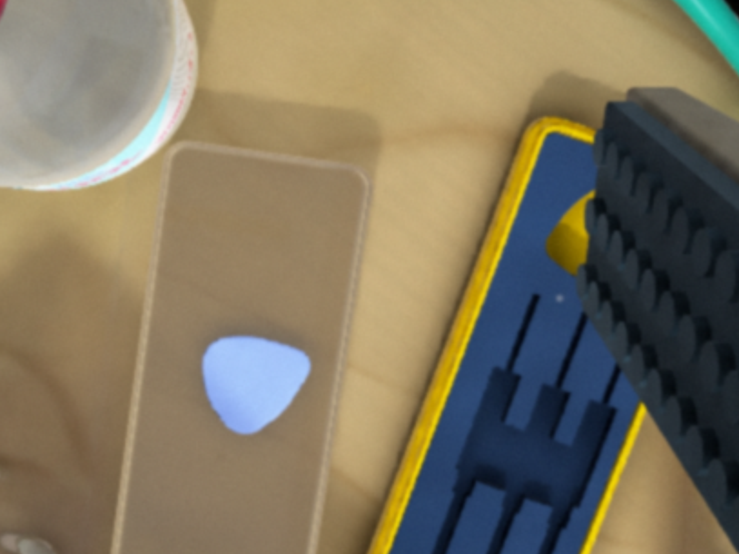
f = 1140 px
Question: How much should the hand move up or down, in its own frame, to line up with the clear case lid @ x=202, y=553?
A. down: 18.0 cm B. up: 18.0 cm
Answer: A

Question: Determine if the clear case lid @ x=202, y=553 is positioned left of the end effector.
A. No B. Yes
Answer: B

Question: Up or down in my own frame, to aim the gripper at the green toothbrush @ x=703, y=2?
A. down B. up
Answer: A

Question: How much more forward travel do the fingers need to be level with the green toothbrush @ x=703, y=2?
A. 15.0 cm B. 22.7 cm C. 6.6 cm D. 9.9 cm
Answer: B

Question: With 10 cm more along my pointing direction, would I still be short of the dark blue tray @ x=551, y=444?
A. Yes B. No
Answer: A

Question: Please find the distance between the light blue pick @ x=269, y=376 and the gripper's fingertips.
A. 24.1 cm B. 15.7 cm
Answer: A

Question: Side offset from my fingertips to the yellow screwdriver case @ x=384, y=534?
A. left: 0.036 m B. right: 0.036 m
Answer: B

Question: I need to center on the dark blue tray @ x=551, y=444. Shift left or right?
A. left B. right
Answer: B

